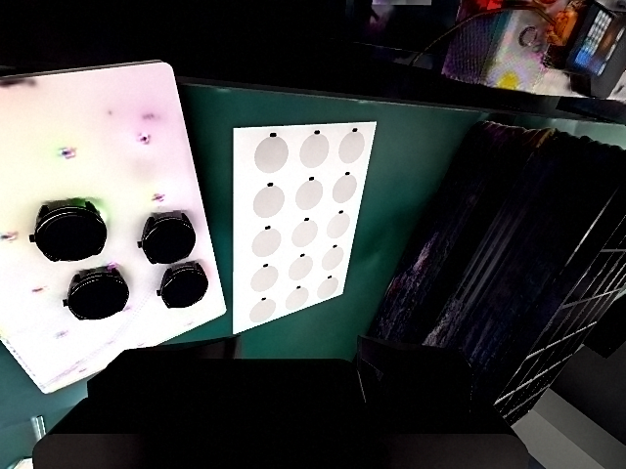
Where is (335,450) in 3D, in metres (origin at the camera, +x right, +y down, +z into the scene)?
(0.005, 0.044, 0.073)

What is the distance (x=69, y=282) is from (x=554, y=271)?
17.86 inches

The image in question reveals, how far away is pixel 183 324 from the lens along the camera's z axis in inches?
13.33

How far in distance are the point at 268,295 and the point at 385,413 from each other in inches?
10.63

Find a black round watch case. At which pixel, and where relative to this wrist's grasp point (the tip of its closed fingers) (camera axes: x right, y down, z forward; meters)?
(84, 233), offset (-0.145, -0.058, 0.059)

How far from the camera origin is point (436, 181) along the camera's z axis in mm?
486

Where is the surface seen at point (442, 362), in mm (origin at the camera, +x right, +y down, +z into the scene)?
(37, 36, 101)

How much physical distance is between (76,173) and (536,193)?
0.438 m

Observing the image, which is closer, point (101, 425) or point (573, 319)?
point (101, 425)

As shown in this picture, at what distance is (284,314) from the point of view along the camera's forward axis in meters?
0.434

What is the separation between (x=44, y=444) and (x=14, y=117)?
7.88 inches

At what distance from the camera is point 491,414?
3.08 inches

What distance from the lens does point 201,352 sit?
0.392 feet

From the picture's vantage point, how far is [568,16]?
439 mm

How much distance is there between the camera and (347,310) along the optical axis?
51.5 cm

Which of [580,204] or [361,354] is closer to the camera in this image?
[361,354]

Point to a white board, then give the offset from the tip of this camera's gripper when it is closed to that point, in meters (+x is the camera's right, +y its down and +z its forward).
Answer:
[247,175], offset (-0.050, -0.109, 0.135)

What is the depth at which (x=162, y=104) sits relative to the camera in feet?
0.781

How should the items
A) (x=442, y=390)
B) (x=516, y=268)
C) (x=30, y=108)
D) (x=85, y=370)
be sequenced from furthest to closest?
(x=516, y=268), (x=85, y=370), (x=30, y=108), (x=442, y=390)
